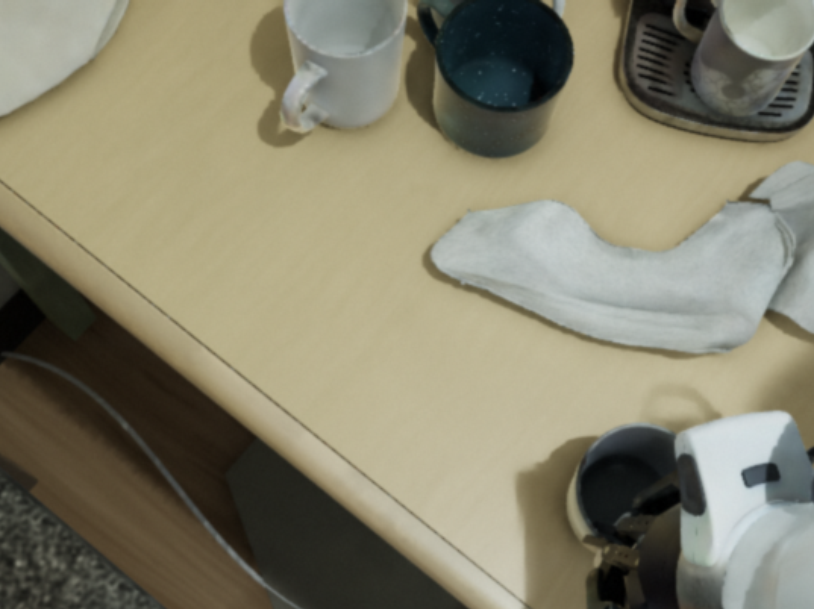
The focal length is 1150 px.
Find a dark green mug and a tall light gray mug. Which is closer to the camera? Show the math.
Dark green mug: at (488, 62), depth ≈ 96.5 cm
Tall light gray mug: at (337, 59), depth ≈ 82.6 cm
Depths: 82.6 < 96.5
Answer: tall light gray mug
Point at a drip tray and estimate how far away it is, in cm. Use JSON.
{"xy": [684, 55], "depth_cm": 96.3}
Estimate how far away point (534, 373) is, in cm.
89.1
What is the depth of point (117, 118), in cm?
93.4
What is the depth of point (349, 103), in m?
0.892
